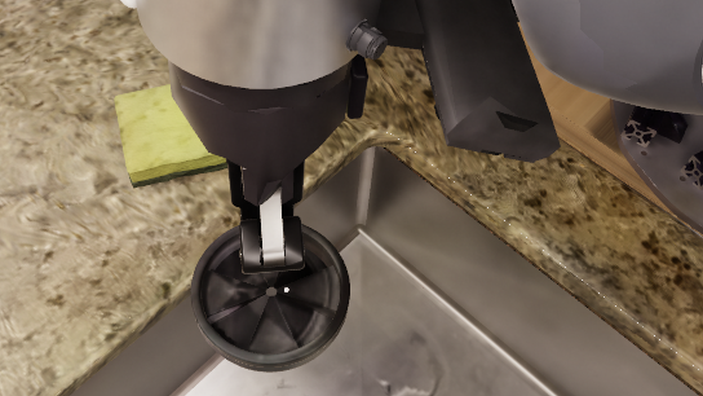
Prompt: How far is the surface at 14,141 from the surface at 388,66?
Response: Roughly 283 mm.

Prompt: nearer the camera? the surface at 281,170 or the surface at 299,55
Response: The surface at 299,55.

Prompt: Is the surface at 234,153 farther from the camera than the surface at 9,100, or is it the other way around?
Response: The surface at 9,100.

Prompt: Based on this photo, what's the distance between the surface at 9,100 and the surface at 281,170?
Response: Roughly 326 mm.

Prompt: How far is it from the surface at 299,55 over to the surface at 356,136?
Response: Roughly 292 mm.

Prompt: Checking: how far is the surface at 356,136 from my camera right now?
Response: Roughly 512 mm.

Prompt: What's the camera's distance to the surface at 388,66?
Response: Roughly 550 mm.

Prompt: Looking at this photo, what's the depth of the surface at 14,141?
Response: Roughly 493 mm.

